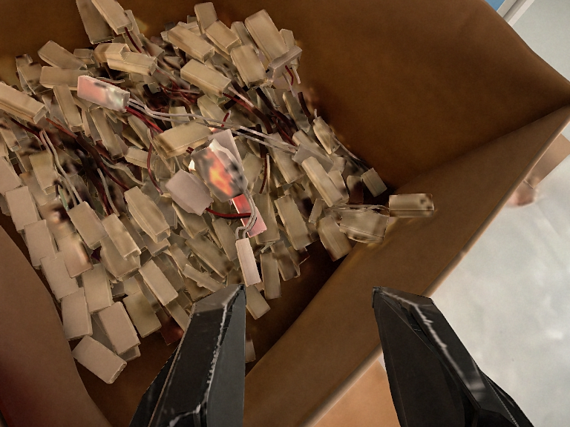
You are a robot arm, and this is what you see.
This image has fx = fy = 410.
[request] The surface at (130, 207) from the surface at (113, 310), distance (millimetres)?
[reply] 54
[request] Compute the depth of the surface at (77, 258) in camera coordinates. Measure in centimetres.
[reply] 21.3
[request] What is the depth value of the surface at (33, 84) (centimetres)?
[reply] 26.1
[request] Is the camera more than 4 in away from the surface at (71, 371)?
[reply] yep
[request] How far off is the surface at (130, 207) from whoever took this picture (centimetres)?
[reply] 21.9
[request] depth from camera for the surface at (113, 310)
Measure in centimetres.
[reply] 20.8
